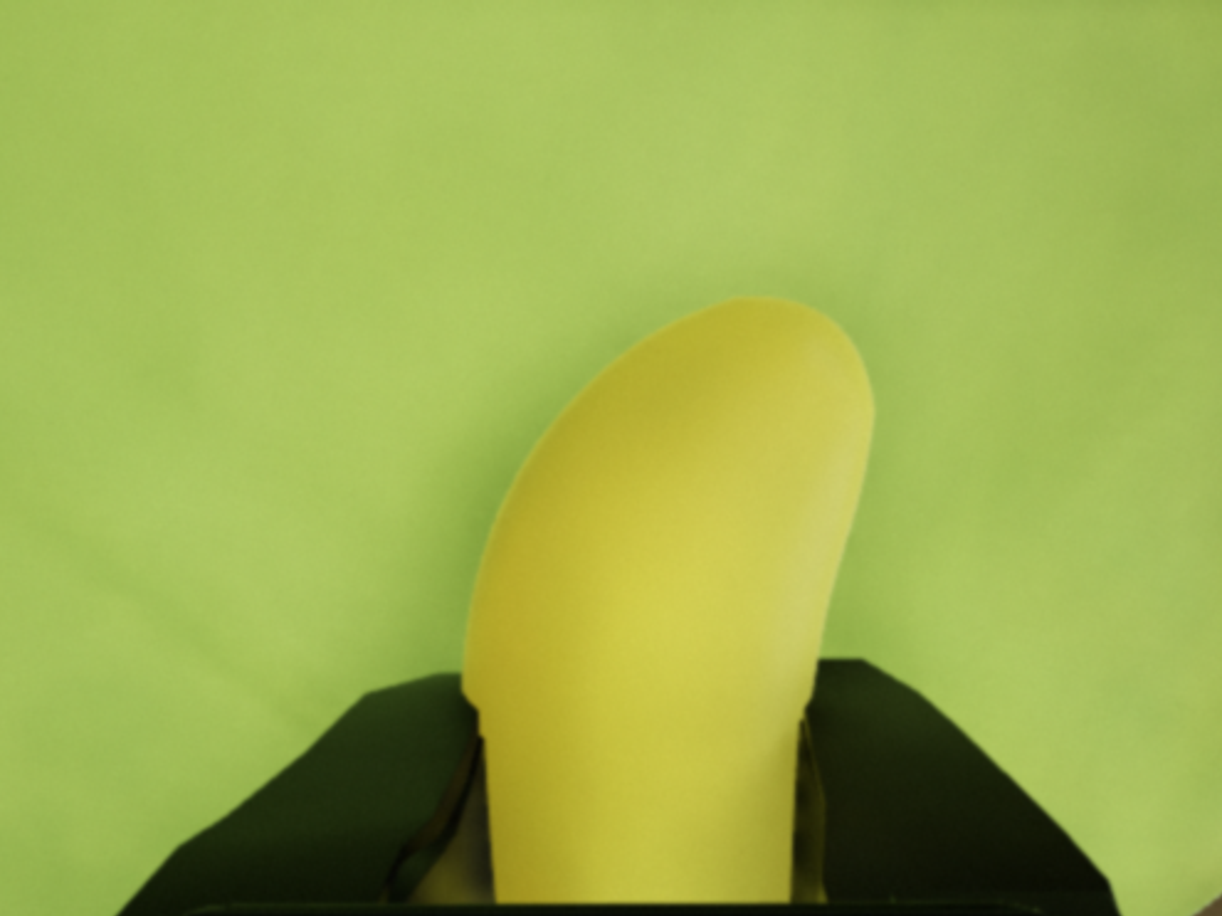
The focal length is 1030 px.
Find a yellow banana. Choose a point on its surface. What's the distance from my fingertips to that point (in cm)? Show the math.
Where the fingertips would meet: pixel (639, 757), depth ≈ 10.0 cm
Yellow banana: pixel (714, 638), depth ≈ 7.8 cm
Forward = object depth - fingertip depth = 7.8 - 10.0 = -2.2 cm
Right of the fingertips ≈ 0.6 cm
Down from the fingertips ≈ -1.4 cm
Distance = √(forward² + right² + down²) = √((-2.2)² + 0.6² + (-1.4)²) = 2.7 cm
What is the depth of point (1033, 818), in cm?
7.0
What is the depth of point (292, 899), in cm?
6.0
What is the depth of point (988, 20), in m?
0.107
